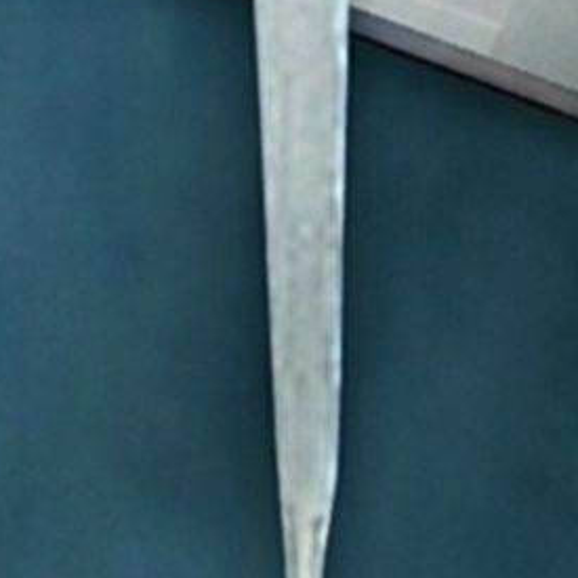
Operator: From this vantage point, how far off is the white toothbrush seen at (293, 26)?
a) 8.8 in b) 5.5 in
Robot: b
Operator: Estimate how far from the lens point (312, 55) is.
a) 5.5 in b) 12.0 in
Robot: a
Operator: Could you estimate how far point (310, 169) is from the camera?
a) 3.7 in b) 8.5 in c) 5.6 in d) 2.4 in
Robot: c
Operator: How far is point (518, 85) from where the picture was taken?
a) 8.7 in b) 13.3 in c) 5.7 in
Robot: c
Operator: How far does point (310, 225) lie from the point of view of this shot?
a) 2.6 in b) 1.2 in c) 11.9 in d) 5.6 in
Robot: d
Operator: Tell me the distance between point (310, 169) and the white toothbrush seen at (293, 26).
a) 0.8 in b) 0.2 in c) 0.4 in d) 1.8 in
Robot: a
